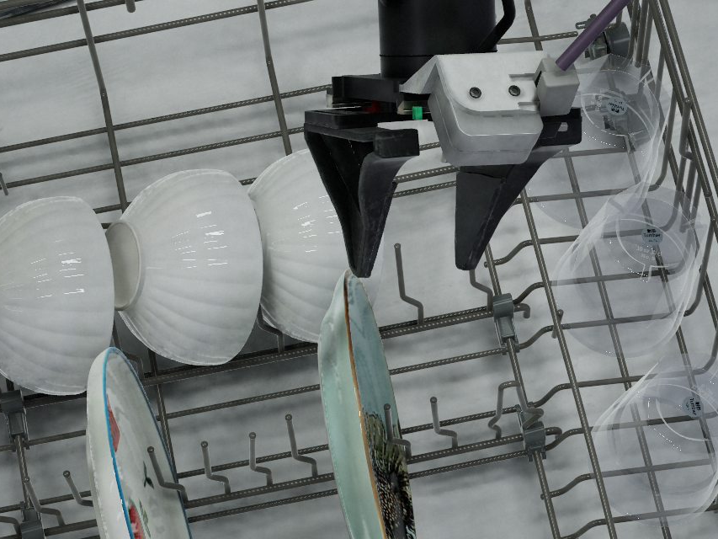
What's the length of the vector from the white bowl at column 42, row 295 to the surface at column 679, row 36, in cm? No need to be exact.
48
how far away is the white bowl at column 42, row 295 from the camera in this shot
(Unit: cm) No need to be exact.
163
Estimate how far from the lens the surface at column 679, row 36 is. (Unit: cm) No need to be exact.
184
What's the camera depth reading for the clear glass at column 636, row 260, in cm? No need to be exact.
163
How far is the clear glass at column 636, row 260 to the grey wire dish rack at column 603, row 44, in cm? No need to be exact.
21
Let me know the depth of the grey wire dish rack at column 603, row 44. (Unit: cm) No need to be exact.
179
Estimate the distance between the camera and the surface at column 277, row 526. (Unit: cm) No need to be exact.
171
